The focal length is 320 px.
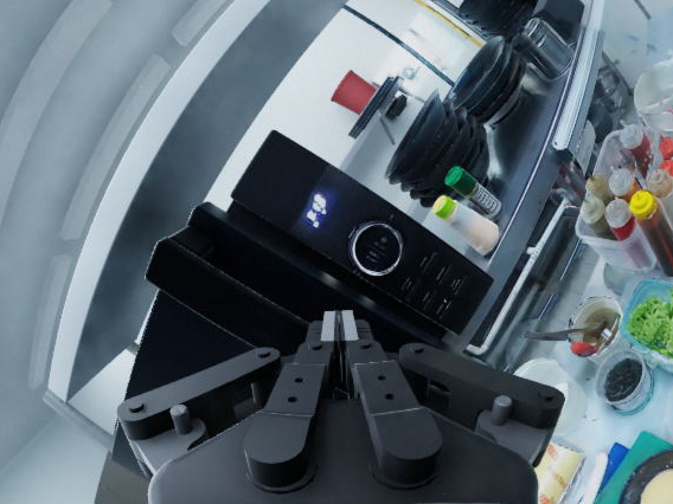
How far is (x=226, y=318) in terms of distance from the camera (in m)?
0.15

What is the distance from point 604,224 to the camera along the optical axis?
0.55m

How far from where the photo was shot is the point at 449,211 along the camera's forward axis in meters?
0.34

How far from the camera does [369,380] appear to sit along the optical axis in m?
0.08

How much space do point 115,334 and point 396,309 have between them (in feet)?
1.48

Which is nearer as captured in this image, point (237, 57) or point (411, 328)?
point (411, 328)

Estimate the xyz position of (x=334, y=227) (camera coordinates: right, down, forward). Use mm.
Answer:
(-1, -20, 265)

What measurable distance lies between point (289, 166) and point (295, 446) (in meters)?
0.23

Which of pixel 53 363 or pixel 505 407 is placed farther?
pixel 53 363

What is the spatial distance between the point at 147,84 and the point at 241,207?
1775mm

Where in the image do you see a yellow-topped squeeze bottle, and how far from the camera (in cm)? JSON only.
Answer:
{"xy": [672, 256], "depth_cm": 40.0}

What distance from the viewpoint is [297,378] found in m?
0.08

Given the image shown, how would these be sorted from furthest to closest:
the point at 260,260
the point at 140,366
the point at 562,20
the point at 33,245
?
the point at 33,245
the point at 562,20
the point at 140,366
the point at 260,260

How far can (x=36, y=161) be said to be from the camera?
37.60 inches

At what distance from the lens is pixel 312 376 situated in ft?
0.27

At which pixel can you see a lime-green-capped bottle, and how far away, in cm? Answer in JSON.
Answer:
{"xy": [461, 219], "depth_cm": 34.4}

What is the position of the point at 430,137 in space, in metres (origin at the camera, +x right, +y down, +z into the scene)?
(0.126, -0.151, 0.387)

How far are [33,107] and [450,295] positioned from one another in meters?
1.51

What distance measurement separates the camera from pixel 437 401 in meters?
0.10
